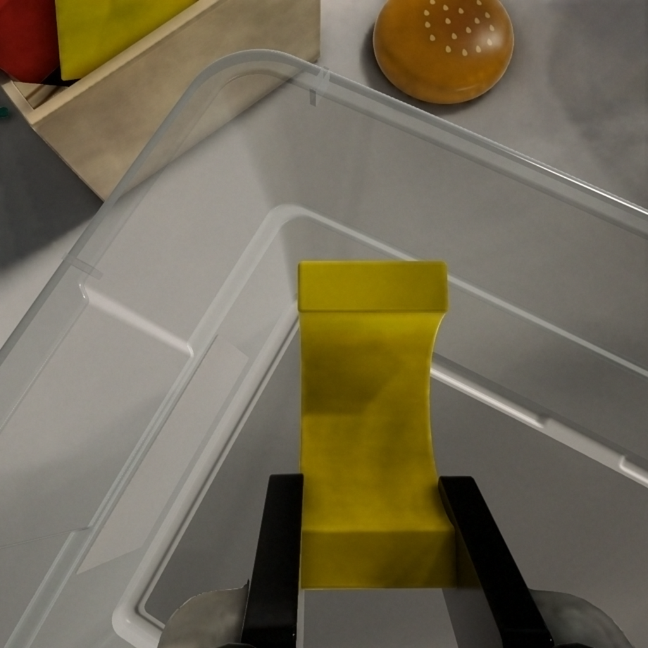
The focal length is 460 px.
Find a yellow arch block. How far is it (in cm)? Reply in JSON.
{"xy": [370, 378], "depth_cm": 10.4}
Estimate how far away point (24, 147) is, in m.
0.224
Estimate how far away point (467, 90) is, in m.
0.224
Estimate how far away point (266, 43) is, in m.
0.203
